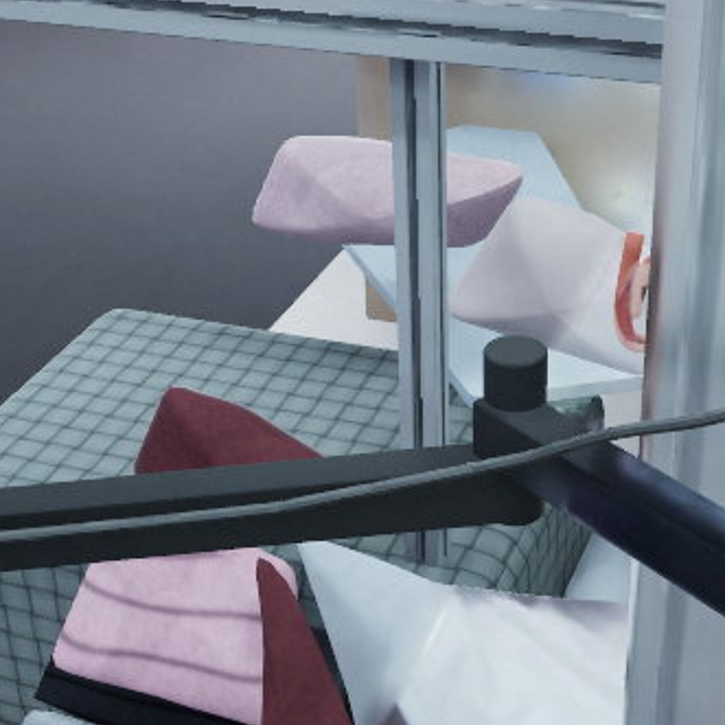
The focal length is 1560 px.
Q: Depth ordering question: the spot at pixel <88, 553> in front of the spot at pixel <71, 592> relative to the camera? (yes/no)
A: Yes.
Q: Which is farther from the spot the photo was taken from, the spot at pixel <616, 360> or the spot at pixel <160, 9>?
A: The spot at pixel <616, 360>.
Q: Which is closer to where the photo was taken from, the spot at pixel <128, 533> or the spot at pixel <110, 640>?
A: The spot at pixel <128, 533>.
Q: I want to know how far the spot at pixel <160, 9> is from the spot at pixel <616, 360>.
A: 38.7 centimetres.
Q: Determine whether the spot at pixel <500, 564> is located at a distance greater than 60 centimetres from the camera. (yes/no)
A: Yes.
